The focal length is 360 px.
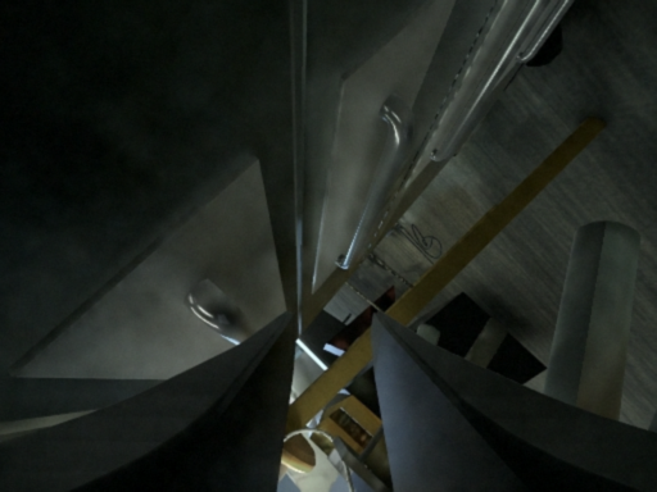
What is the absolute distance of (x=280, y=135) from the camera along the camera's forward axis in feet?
0.258

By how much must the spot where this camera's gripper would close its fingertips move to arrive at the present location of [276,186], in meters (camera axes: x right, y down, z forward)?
(-0.015, -0.039, -0.012)

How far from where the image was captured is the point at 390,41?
0.089 m

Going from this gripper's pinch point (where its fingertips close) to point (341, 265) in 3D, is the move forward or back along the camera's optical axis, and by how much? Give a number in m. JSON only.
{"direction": "forward", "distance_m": 0.156}

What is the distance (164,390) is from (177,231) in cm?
3.1

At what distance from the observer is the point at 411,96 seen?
138 mm

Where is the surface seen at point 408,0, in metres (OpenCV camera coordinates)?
(0.020, -0.060, 0.087)

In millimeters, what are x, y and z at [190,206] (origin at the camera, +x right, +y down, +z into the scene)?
(-27, -8, 69)

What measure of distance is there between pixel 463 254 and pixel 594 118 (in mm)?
383

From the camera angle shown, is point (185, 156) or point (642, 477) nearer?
point (642, 477)

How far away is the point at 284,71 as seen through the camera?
0.064 m

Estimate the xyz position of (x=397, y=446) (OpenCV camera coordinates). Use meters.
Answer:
(0.014, 0.042, 0.075)

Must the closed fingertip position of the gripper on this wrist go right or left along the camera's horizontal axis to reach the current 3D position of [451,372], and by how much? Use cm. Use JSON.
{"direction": "right", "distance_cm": 1.7}

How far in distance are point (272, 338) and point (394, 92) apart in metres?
0.090

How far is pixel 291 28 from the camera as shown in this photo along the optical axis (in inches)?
2.52

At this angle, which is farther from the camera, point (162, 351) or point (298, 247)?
point (298, 247)

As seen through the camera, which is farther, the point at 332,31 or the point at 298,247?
the point at 298,247

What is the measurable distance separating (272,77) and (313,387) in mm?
554

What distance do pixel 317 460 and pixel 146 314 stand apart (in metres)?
1.264

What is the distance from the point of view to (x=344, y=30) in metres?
0.072

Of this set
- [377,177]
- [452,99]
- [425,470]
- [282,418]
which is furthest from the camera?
[452,99]

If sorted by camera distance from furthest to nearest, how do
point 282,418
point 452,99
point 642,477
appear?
point 452,99 → point 282,418 → point 642,477

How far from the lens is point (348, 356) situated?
56.7cm

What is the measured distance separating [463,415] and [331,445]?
1.194 m

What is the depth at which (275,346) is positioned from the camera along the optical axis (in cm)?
7.1

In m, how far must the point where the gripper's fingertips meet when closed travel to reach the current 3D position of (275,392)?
0.037

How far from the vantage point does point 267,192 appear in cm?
9.3
